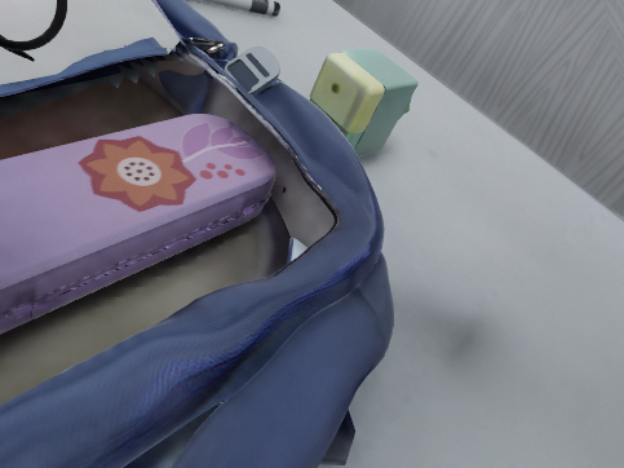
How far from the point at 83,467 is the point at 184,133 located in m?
0.228

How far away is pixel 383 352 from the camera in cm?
25.2

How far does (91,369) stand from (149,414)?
23 mm

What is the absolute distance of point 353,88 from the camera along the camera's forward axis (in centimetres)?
43.2

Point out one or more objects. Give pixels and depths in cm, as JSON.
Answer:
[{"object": "whiteboard marker", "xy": [224, 0], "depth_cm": 60.2}, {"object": "purple pencil case", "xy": [101, 229], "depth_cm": 27.1}]

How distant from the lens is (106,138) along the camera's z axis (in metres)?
0.318

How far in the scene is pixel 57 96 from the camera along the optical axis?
0.321 metres

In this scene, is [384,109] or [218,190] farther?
[384,109]

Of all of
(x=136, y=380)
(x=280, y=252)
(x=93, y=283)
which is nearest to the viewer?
(x=136, y=380)

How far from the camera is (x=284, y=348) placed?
0.690ft

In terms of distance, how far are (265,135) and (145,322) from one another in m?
0.162

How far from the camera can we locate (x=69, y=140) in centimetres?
36.1

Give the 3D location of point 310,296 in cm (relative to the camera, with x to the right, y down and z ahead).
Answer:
(-0.1, 2.4, 22.4)

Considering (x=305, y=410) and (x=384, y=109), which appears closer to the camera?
(x=305, y=410)

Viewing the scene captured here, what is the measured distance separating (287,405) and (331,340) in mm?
34

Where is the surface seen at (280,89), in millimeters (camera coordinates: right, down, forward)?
(-22, -98, 370)

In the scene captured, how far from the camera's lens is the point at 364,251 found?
26.2 centimetres

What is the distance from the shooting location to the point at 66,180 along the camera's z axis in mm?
284
